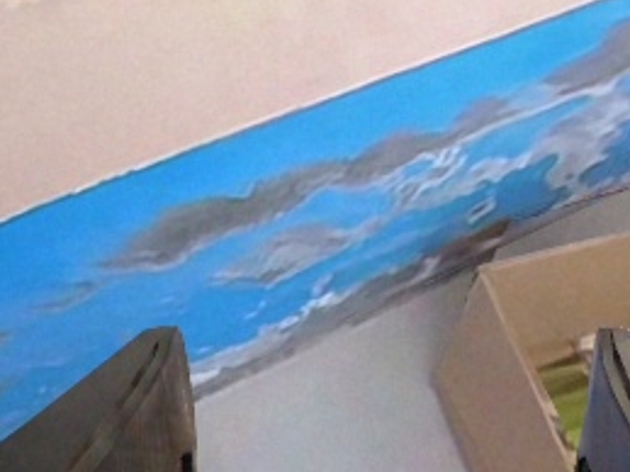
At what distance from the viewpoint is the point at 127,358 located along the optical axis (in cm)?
10.1

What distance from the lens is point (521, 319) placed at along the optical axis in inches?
65.48

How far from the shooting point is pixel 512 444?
156.4 centimetres

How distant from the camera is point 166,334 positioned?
0.106m

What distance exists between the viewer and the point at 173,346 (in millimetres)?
105

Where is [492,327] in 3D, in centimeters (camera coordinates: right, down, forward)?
(22.6, 11.7, 148.1)

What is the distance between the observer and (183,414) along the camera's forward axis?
103mm

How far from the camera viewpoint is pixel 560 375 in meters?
1.742

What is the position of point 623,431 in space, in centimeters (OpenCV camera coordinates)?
(2.3, 1.4, 8.5)

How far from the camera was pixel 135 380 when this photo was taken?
95mm

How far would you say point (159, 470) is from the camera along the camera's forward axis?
95 mm

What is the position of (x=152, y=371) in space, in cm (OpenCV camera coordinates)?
(-1.3, 1.1, 9.7)
